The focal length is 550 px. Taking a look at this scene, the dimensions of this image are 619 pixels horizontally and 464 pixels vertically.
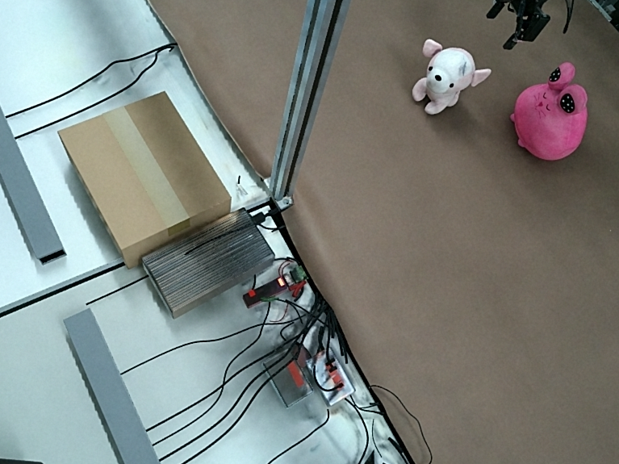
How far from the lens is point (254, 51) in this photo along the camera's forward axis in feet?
4.429

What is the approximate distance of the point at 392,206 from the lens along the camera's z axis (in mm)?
1237

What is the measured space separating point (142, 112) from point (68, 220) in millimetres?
267

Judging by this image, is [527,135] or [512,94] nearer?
[527,135]

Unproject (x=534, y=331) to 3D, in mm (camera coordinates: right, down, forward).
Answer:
(479, 211, 1171)

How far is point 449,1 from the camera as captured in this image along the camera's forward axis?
5.049ft

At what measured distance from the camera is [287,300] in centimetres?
110.7

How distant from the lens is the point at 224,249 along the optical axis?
1078mm

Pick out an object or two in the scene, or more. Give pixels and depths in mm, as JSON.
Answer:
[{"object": "pink toy", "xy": [548, 118], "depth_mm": 1269}, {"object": "carton", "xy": [158, 164], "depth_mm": 1071}]

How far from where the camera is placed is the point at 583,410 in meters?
1.119

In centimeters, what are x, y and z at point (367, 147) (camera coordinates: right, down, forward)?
(13.7, -20.0, 129.1)

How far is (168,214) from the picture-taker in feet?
3.386

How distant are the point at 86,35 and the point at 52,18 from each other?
0.094m

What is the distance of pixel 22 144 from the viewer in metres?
1.158

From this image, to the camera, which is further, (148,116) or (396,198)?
(396,198)

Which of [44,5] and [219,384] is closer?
[219,384]

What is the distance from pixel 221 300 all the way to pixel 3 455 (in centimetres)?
45.2

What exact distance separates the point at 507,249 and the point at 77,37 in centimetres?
112.1
